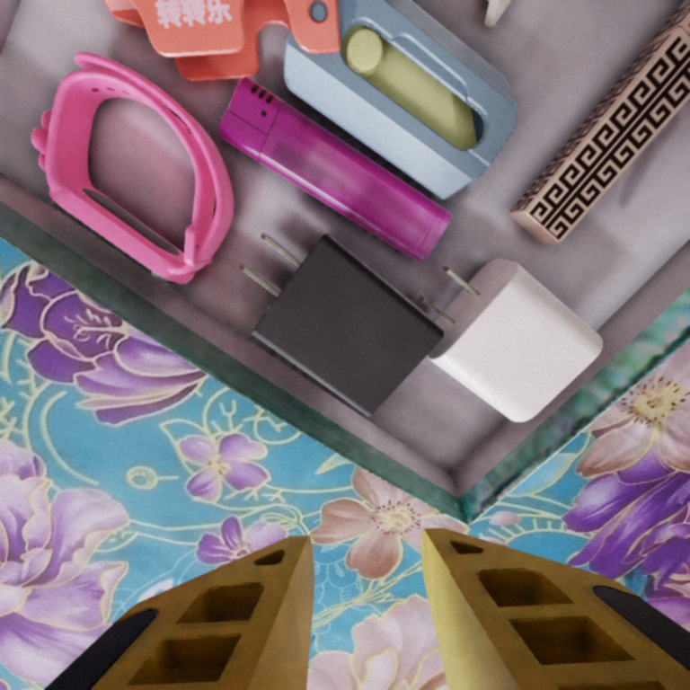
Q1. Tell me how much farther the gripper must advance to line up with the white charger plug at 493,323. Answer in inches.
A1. 1.7 in.

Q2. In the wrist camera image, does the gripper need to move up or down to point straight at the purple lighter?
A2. Up.

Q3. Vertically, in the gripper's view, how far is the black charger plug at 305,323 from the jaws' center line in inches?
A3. 1.9 in up.

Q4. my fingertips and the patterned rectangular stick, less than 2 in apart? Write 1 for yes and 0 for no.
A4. 0

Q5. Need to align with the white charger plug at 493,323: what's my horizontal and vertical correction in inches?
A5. 1.7 in right, 1.9 in up.

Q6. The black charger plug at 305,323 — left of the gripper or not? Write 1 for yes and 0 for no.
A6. 1

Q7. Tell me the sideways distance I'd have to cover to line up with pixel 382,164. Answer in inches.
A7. 0.3 in right.

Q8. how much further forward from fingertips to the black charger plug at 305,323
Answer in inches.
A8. 1.6 in.

